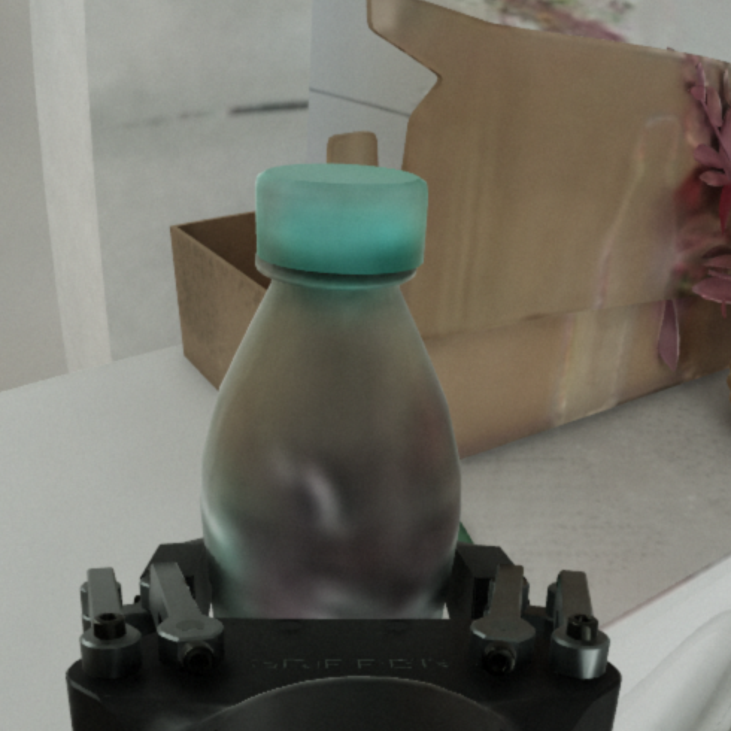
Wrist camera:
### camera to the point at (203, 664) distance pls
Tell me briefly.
I'd estimate 11.2 cm.

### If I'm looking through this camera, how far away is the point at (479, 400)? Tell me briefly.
The camera is 50.4 cm from the point at (479, 400).

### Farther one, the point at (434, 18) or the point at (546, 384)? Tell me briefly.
The point at (546, 384) is further.

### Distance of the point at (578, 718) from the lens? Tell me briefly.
I'd estimate 10.6 cm.

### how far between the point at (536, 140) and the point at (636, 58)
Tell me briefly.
9.3 cm

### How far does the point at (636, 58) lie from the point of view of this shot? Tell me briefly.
I'd estimate 42.3 cm.

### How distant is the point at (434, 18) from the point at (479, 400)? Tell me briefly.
Somewhere around 25.0 cm.

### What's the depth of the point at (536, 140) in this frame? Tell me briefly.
The depth is 40.8 cm.

